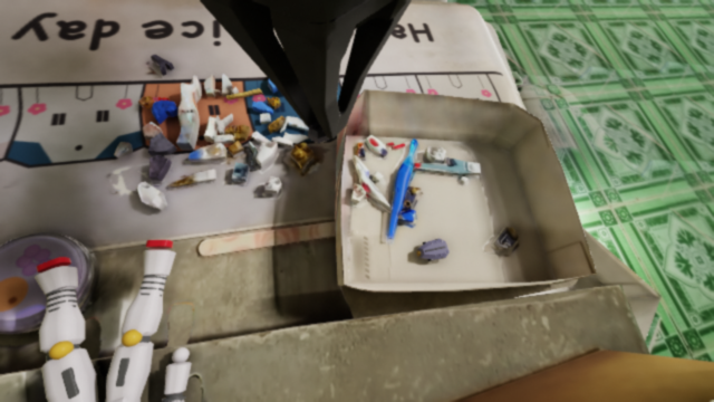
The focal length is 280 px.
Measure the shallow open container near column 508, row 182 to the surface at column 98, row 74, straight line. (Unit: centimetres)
approximately 42.5 cm
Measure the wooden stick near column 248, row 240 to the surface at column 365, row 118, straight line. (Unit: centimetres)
approximately 15.7 cm
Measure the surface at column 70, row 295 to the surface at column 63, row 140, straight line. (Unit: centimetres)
approximately 15.5 cm
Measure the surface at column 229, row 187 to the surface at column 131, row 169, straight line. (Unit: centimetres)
approximately 8.4 cm
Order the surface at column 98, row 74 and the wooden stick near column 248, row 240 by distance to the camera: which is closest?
the wooden stick near column 248, row 240
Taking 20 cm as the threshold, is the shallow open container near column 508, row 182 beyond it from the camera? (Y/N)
Y
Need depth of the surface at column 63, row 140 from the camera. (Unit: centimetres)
approximately 24.7 cm
